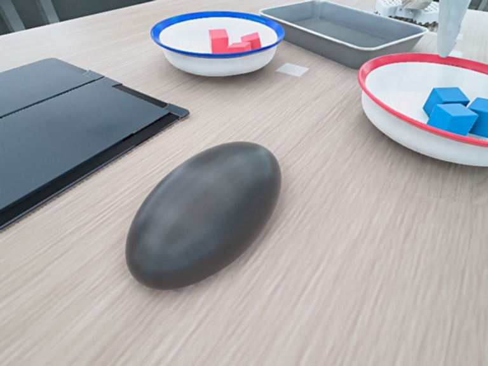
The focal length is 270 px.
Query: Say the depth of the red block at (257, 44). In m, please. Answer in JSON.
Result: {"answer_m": 0.295}
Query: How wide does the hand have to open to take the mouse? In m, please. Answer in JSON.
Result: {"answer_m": 0.055}
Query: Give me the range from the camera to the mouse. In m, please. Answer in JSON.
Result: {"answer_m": 0.129}
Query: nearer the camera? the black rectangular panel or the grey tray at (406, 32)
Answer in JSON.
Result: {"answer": "black rectangular panel"}
